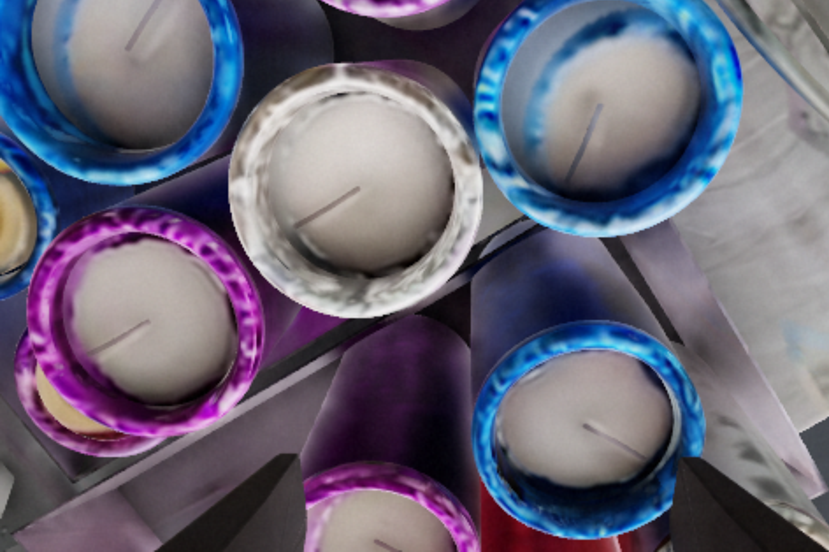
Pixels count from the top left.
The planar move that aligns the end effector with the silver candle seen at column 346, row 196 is 30 mm left and 22 mm up.
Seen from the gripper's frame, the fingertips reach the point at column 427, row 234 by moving 12 mm left, 13 mm up and 63 mm forward.
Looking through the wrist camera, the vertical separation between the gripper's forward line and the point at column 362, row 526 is 59 mm down.
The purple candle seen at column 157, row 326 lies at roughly 164 mm from the camera.
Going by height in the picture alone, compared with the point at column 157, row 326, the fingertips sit lower.
